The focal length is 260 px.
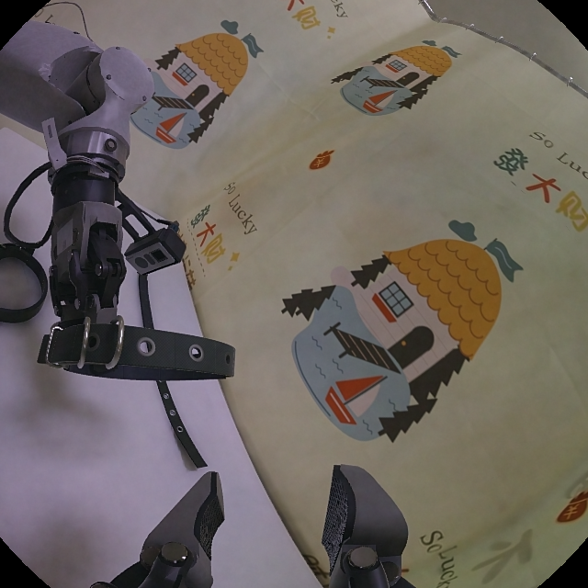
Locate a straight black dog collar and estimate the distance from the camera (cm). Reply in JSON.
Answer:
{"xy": [187, 444], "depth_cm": 29.3}

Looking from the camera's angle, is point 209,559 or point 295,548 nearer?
point 209,559

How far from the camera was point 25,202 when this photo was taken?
266 mm

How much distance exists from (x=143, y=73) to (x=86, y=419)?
369 mm

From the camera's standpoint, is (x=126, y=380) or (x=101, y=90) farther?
(x=126, y=380)

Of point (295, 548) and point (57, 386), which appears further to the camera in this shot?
point (295, 548)

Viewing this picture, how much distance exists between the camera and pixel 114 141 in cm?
15.1

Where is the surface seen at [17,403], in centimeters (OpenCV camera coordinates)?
(-28.3, 11.3, 14.4)

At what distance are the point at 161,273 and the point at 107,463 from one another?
41.5 cm

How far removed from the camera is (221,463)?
327 mm

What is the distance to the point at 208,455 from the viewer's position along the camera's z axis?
32.0 cm

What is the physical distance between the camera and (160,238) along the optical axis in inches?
9.12

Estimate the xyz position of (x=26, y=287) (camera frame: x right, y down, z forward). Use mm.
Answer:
(-359, -9, 221)

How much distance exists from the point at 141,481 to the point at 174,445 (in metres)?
0.079

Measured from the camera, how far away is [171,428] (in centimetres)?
30.5

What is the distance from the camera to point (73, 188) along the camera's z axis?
134 millimetres

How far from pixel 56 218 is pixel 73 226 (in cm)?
2.8

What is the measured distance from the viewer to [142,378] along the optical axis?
184 mm
